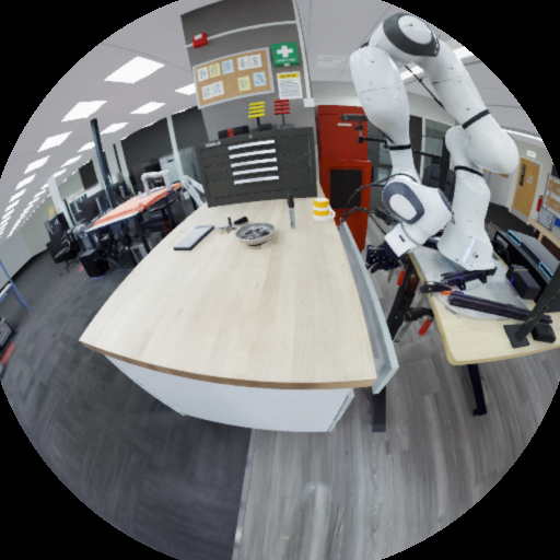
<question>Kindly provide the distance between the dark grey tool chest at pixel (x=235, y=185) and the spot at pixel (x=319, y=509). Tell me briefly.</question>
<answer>It comes to 181.0 centimetres.</answer>
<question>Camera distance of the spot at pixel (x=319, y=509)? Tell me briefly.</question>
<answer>Estimated at 52.0 centimetres.</answer>
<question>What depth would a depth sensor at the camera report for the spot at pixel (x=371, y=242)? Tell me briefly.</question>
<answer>It's 234.6 centimetres away.</answer>
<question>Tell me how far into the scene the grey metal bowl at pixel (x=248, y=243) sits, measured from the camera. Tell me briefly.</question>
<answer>Around 67.0 centimetres.</answer>
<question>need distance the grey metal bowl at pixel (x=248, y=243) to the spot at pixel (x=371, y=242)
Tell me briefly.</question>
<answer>Around 211.1 centimetres.</answer>
